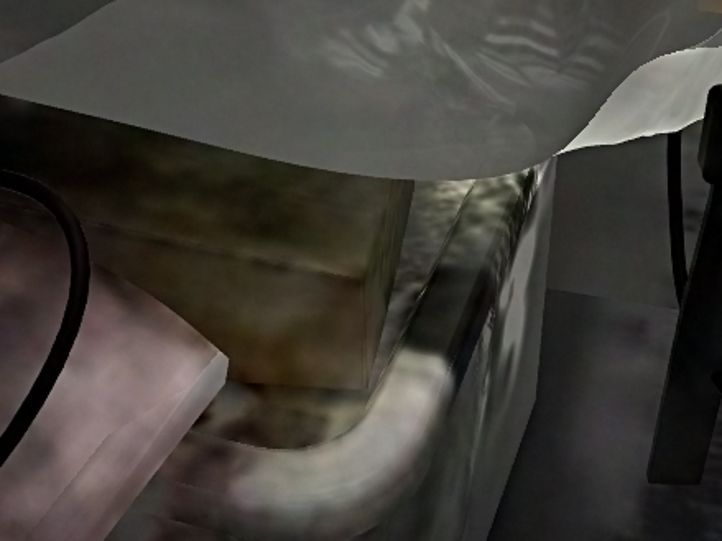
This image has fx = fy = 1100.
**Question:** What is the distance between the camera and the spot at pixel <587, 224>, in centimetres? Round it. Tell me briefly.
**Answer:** Looks like 139 centimetres.

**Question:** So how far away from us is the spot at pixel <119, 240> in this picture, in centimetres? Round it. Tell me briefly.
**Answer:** Approximately 41 centimetres.

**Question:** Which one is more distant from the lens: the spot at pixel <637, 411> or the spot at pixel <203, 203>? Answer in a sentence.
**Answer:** It would be the spot at pixel <637, 411>.

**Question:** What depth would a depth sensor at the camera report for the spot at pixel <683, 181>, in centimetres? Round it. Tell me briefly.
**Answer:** About 146 centimetres from the camera.

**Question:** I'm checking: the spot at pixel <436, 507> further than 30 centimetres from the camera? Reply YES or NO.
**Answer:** YES

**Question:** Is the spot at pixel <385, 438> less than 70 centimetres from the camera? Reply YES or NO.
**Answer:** YES

